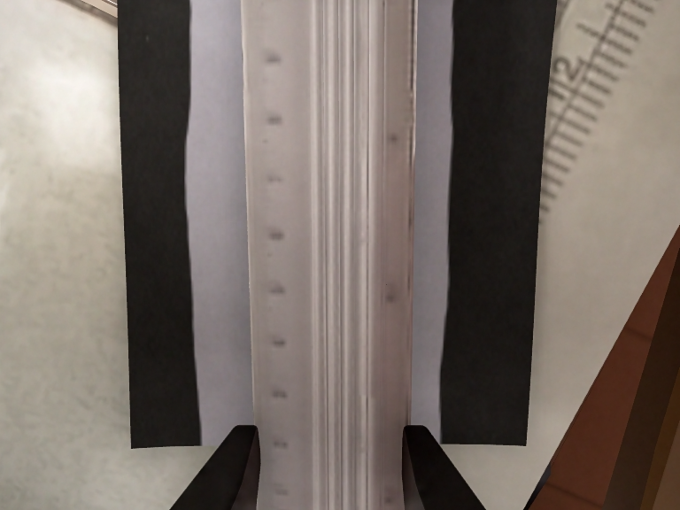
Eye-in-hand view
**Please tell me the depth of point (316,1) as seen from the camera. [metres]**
Approximately 0.078 metres.

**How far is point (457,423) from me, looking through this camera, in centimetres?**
It's 11.0 centimetres away.

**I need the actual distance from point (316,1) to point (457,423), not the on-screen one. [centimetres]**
About 9.3 centimetres apart.

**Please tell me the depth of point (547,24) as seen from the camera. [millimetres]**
It's 101 millimetres away.

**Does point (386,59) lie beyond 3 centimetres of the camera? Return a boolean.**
true

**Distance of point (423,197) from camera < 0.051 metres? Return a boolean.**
false

